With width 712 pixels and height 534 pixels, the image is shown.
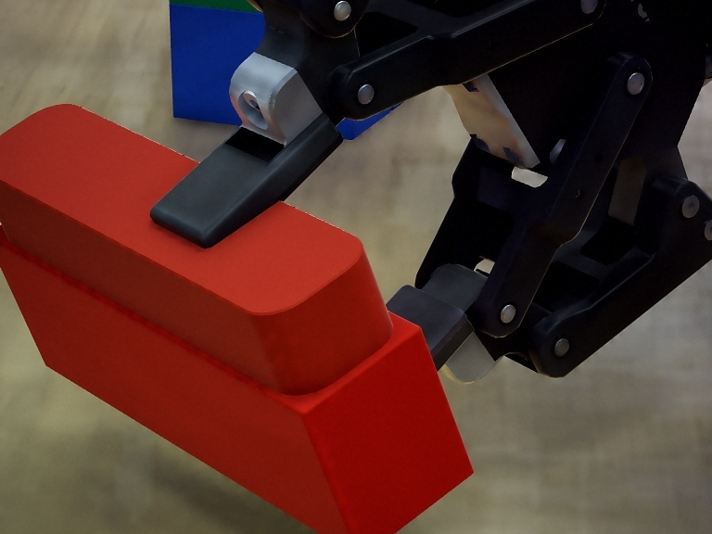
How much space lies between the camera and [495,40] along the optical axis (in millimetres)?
598

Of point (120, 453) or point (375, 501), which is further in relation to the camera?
point (120, 453)

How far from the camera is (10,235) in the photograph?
64.5 cm

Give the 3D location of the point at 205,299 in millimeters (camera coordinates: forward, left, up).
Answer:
(569, 30, -7)

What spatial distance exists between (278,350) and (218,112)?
1.194 feet

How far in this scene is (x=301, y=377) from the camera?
1.838 feet

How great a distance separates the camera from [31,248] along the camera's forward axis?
63.8cm

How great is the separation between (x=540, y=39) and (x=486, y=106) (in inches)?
0.85

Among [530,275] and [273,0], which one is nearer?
[273,0]

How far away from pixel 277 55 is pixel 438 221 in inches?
9.72

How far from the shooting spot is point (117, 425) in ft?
2.292

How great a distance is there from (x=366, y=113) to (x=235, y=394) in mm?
63

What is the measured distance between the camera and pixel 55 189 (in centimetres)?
61.8

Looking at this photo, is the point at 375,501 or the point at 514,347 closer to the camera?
the point at 375,501

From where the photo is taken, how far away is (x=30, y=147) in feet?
2.090

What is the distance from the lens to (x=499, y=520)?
2.124 ft

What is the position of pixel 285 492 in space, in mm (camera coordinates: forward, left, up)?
(591, 15, -46)
